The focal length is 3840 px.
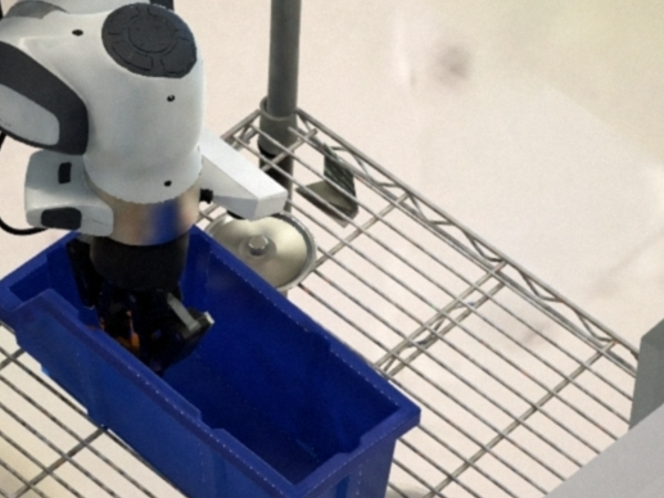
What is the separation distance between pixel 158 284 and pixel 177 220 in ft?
0.236

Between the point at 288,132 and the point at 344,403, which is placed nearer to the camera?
the point at 344,403

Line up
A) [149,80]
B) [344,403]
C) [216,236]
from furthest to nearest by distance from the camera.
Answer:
[216,236]
[344,403]
[149,80]

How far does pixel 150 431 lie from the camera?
2.967 m

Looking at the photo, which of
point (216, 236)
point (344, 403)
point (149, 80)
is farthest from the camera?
point (216, 236)

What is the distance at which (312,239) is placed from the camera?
316.6 centimetres

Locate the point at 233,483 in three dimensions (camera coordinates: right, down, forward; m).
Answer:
(-0.075, 0.177, 2.906)

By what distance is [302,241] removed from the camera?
124.69 inches

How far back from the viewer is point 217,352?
304.2 cm

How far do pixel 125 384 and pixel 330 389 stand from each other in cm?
15.8

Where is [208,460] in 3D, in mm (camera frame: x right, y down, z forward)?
(-93, 159, 2898)

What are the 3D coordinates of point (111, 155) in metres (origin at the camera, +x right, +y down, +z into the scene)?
(-0.161, -0.068, 2.807)

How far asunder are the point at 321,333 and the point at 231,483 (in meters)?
0.134

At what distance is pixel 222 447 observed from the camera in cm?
285.4

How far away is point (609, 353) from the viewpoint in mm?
3130

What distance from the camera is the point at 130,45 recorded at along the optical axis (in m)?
2.758

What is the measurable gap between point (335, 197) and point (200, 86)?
19.48 inches

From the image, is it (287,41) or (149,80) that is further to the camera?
(287,41)

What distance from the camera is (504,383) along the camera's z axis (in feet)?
10.097

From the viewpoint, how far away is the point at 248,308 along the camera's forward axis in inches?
117.17

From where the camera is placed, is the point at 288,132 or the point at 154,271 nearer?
the point at 154,271

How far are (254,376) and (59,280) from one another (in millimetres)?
187

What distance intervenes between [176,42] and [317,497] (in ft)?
1.163
